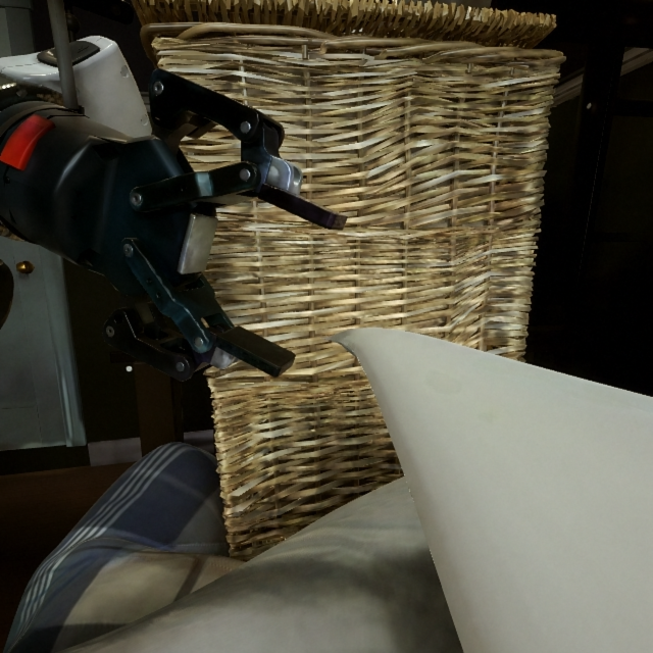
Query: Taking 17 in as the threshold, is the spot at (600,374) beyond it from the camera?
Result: yep
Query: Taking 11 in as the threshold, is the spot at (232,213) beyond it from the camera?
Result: yep
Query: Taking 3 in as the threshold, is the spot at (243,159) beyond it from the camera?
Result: yep
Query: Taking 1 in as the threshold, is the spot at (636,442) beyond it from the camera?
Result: yep
